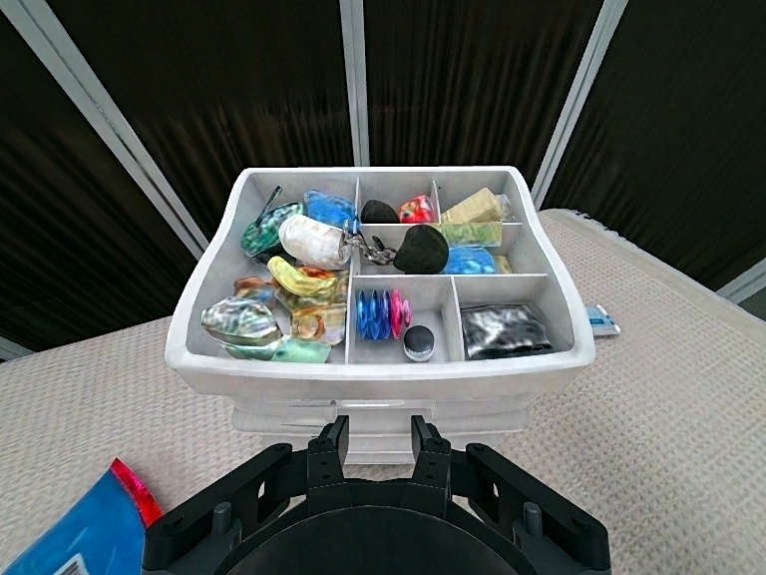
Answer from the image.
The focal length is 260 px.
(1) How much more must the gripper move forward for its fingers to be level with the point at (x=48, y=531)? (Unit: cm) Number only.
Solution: 6.1
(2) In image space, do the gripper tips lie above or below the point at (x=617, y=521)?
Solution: above
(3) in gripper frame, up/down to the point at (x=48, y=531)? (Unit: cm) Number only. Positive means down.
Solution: 10.0
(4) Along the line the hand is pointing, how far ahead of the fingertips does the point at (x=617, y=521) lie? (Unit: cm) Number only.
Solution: 9.4
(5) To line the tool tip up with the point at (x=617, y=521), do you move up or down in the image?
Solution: down
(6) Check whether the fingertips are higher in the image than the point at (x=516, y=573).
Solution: yes
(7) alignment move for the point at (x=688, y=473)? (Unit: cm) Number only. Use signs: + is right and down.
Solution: [32.1, 8.6]
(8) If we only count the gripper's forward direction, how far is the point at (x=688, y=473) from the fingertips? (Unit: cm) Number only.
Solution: 11.6
